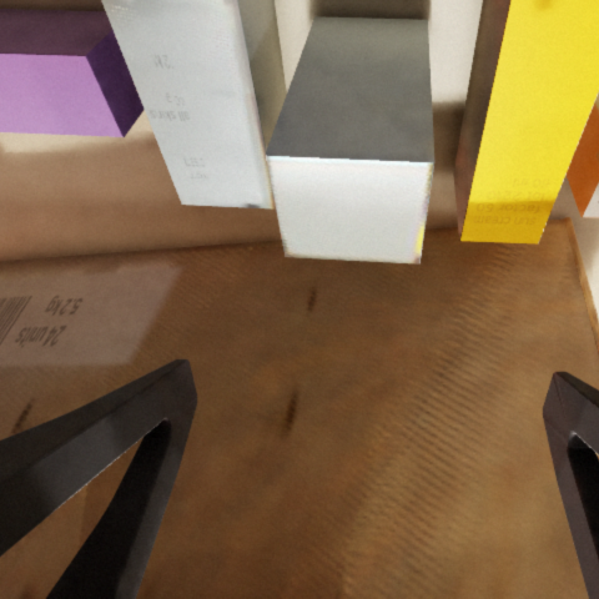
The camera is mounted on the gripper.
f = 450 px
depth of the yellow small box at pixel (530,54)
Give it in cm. Along the camera's viewing axis, the yellow small box at pixel (530,54) is 16 centimeters out.
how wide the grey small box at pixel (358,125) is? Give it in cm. The width of the grey small box at pixel (358,125) is 5 centimeters.
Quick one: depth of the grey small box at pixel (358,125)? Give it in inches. Measured from the camera, the grey small box at pixel (358,125) is 6 inches away.
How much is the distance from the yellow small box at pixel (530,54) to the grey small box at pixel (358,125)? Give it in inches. The actual distance between the yellow small box at pixel (530,54) and the grey small box at pixel (358,125) is close to 3 inches.
